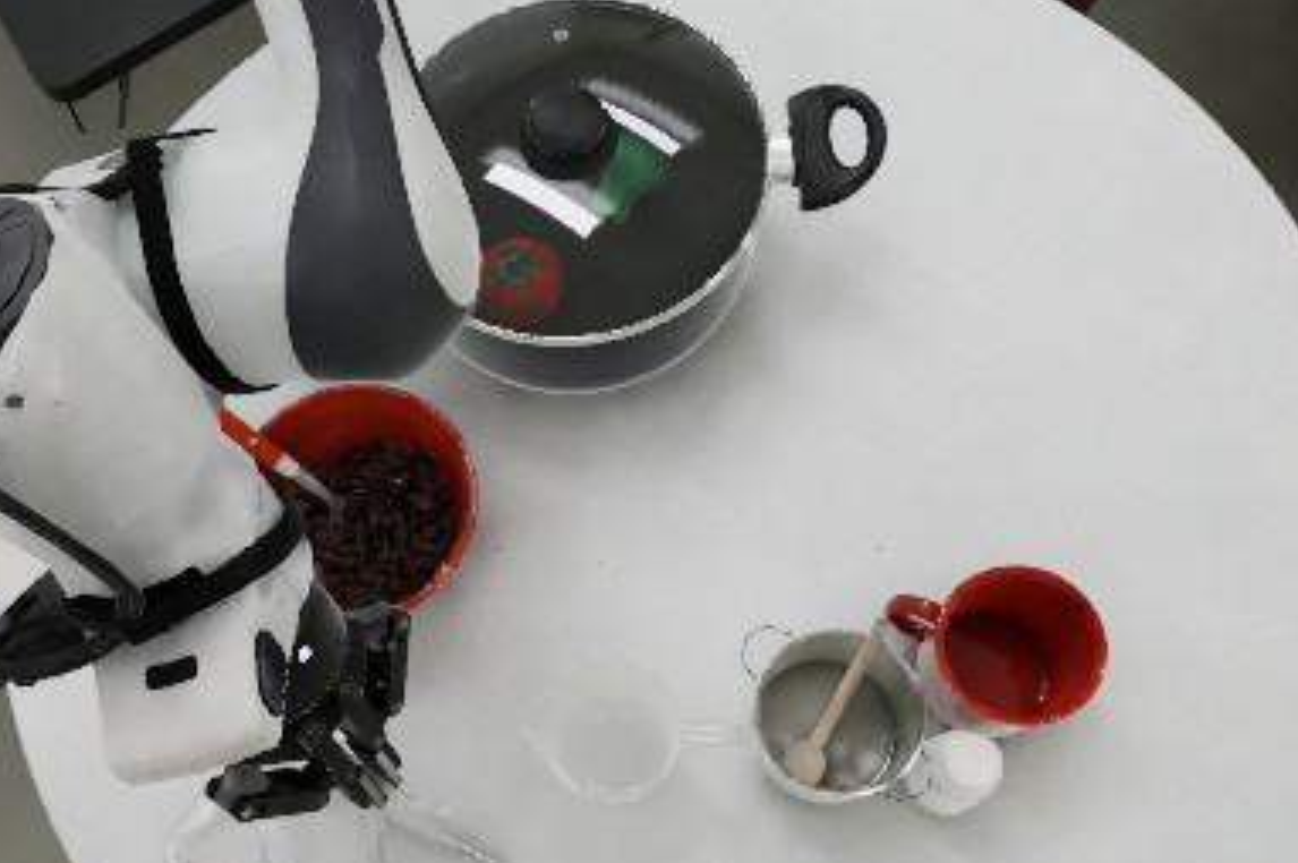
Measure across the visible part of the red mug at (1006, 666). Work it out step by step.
Actual size ≈ 8.8 cm
Opposite edges: (979, 571), (1024, 726)
Size in pixels = √((1024 − 979)² + (726 − 571)²) = 161 px
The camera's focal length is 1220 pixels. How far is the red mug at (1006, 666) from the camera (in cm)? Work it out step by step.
Depth = focal length × actual size / size in pixels = 1220 × 8.8 / 161 = 66.7 cm
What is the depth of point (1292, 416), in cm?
76.8
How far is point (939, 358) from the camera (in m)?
0.805
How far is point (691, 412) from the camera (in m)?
0.813
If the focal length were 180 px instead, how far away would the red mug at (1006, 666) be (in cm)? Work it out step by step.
Depth = focal length × actual size / size in pixels = 180 × 8.8 / 161 = 9.8 cm
